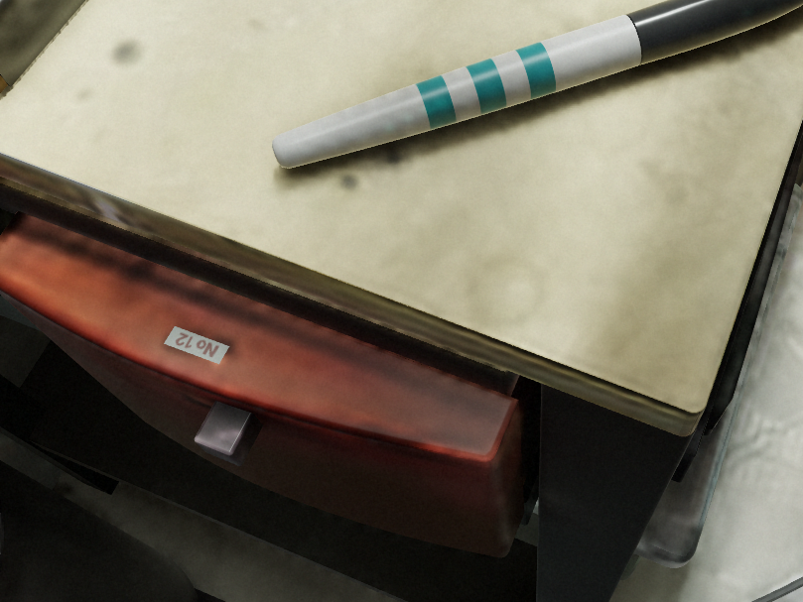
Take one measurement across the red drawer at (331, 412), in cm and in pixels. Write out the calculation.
Actual span ≈ 14.3 cm
Endpoints: (19, 311), (525, 476)
Span in the image = sqrt((525 - 19)^2 + (476 - 311)^2) = 532 px
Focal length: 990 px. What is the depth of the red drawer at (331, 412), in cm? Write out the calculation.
Distance from the camera = focal length * actual span / span in the image = 990 * 14.3 / 532 = 26.6 cm
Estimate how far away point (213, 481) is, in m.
0.944
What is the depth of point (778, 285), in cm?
123.0
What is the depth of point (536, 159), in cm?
22.7
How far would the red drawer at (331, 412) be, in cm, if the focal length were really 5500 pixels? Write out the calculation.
Distance from the camera = focal length * actual span / span in the image = 5500 * 14.3 / 532 = 147.8 cm
